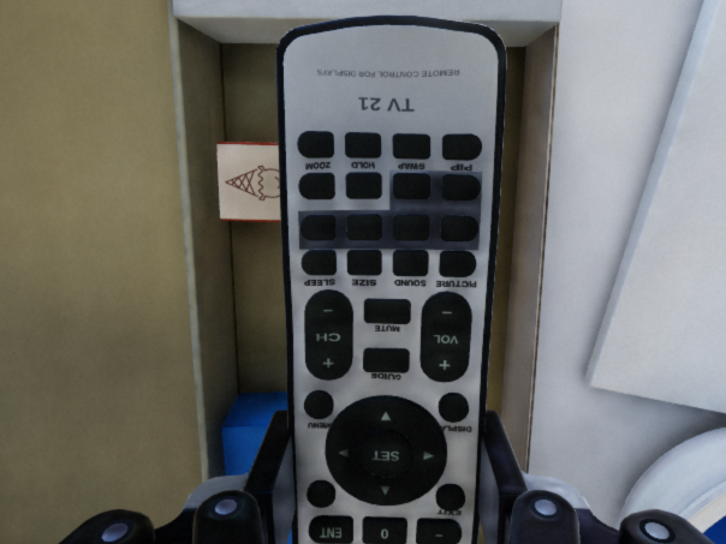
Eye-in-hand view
The surface at (87, 515): less than 30 centimetres from camera? Write 1 for yes and 0 for no.
1

How much farther into the scene does the black silver remote at (393, 336) lie than the surface at (628, 532) (centimeters)? Number only.
3.0

the depth at the surface at (560, 338) (centimeters)? Number only.
22.6

